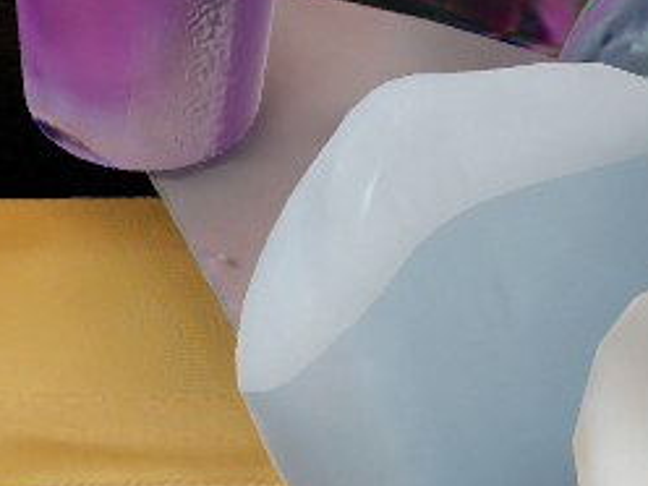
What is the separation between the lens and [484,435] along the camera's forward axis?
355 millimetres

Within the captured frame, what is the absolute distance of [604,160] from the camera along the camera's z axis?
0.336 meters

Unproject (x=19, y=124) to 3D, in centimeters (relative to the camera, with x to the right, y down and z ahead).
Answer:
(-10.3, -4.0, 61.3)

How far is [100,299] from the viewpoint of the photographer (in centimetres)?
49.9

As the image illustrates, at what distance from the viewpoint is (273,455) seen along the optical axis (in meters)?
0.370

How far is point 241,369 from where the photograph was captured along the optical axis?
1.193 ft

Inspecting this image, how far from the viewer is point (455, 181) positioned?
0.332 m

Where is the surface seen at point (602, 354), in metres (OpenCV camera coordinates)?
(0.036, 0.014, 0.234)

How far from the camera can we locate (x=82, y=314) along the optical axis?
0.495 meters

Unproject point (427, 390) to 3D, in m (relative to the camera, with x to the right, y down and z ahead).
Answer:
(0.020, 0.028, 0.345)

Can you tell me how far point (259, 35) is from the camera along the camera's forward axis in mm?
473

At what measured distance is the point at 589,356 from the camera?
1.167ft
